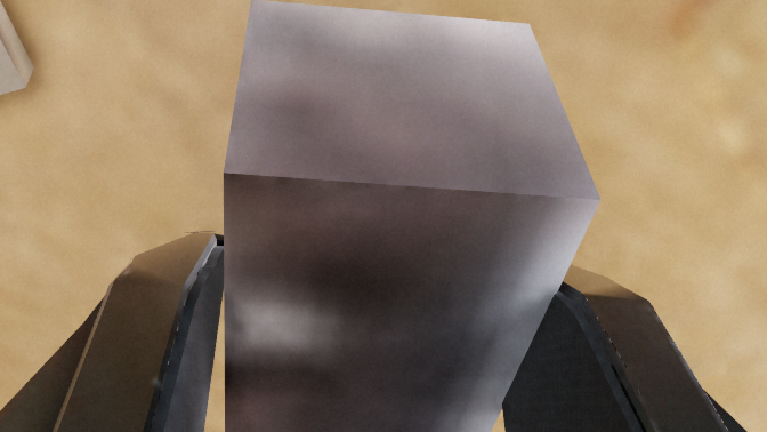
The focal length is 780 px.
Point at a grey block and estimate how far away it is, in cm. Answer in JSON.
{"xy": [348, 290], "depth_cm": 8.2}
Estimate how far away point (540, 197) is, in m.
0.072
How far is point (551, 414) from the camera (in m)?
0.080
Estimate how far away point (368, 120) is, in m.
0.078
